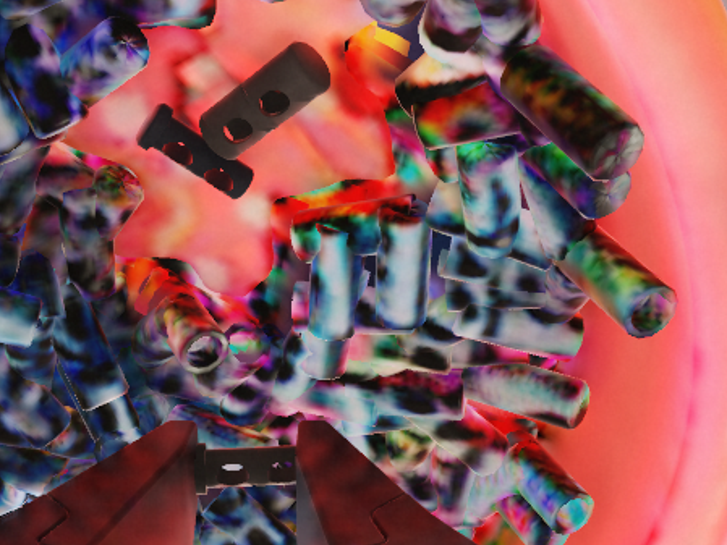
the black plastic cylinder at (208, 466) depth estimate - 166 millimetres
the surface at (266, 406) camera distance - 196 millimetres
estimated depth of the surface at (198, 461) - 165 millimetres
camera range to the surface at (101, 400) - 179 millimetres
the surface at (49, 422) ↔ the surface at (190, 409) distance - 24 millimetres
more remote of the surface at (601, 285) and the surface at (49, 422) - The surface at (49, 422)
